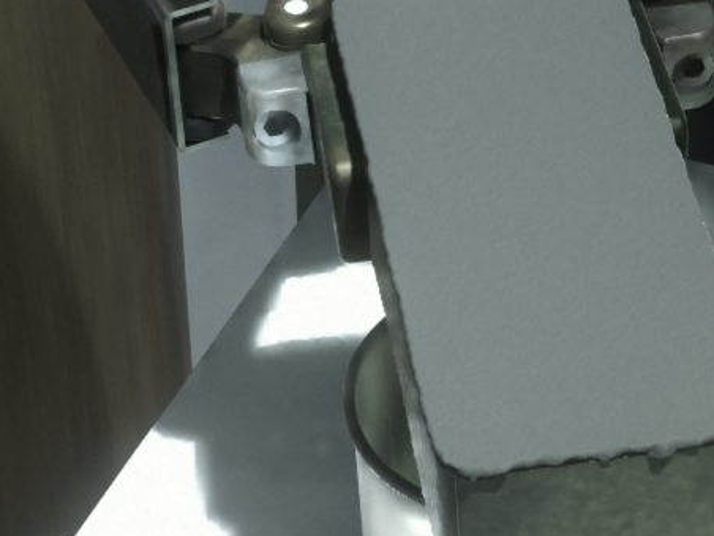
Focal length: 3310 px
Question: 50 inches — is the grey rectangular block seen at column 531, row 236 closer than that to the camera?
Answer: yes

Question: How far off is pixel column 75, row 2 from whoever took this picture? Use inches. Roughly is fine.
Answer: approximately 59 inches

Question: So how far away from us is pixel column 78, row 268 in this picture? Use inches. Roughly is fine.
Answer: approximately 63 inches

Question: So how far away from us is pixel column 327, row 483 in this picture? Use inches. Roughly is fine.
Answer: approximately 26 inches

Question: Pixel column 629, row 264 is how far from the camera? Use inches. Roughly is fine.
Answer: approximately 20 inches

